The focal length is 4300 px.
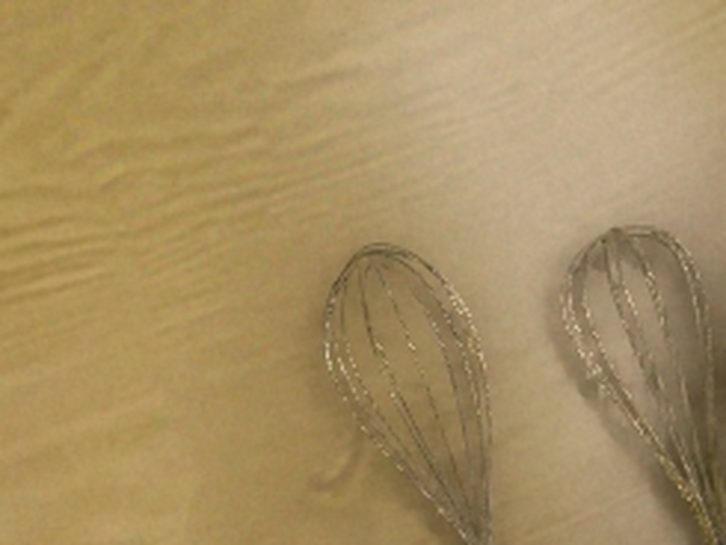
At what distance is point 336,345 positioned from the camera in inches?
72.37

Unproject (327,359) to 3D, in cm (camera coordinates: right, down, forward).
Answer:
(-1.5, 3.7, 183.0)

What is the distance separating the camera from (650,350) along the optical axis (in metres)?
1.799

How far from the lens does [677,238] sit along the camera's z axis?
1.822m

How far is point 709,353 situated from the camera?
1821 mm

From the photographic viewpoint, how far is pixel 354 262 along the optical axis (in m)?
1.825

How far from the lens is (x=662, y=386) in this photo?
1803mm

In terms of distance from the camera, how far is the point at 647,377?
1847mm

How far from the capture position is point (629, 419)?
1.816m

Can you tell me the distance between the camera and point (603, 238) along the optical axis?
5.985 feet
